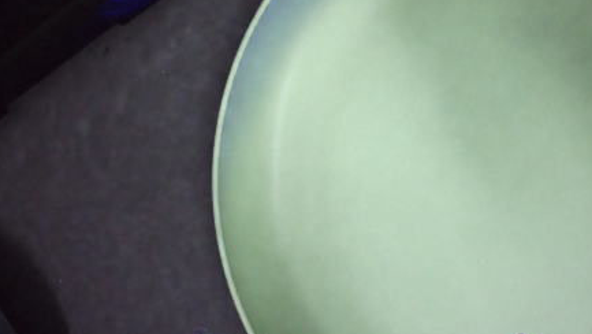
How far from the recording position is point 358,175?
24.5 centimetres

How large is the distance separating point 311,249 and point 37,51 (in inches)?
5.73

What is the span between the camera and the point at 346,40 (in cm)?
24.8

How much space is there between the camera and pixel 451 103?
23.0 cm

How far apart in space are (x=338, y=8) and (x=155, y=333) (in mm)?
145

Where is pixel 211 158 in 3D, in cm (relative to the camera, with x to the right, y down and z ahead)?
(-3.2, -0.3, 28.0)

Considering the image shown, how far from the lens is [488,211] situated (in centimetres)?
22.3

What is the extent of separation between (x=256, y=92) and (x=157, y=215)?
0.07 m

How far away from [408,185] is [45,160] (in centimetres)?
17.0

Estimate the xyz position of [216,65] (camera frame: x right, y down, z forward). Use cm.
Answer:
(-3.0, -3.9, 28.1)

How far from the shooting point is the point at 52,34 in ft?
0.98

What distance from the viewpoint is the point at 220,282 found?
0.28 meters

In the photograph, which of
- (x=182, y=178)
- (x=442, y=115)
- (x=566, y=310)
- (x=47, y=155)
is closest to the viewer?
(x=566, y=310)

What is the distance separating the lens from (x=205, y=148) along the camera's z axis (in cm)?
28.2

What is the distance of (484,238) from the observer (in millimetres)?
223

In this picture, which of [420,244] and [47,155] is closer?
[420,244]

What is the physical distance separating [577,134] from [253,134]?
0.11 m

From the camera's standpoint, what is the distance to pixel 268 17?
242 mm

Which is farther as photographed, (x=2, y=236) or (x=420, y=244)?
(x=2, y=236)

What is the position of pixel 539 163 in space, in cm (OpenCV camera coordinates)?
(7.4, -0.1, 21.6)

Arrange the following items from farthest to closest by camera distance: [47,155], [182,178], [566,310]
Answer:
[47,155], [182,178], [566,310]

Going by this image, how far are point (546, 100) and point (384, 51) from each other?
2.23 inches

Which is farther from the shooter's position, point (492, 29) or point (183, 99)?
point (183, 99)
